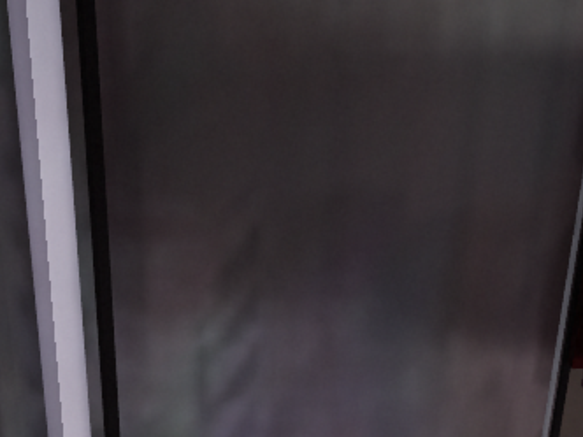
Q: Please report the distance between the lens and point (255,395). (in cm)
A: Maybe 6.2 cm.
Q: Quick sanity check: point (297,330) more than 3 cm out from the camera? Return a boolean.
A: true
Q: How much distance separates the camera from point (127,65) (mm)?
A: Roughly 49 mm from the viewpoint.
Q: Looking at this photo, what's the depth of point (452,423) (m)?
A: Roughly 0.078 m.
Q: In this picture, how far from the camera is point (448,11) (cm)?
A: Around 6.2 cm.
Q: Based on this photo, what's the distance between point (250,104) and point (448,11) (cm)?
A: Looks like 1.4 cm.
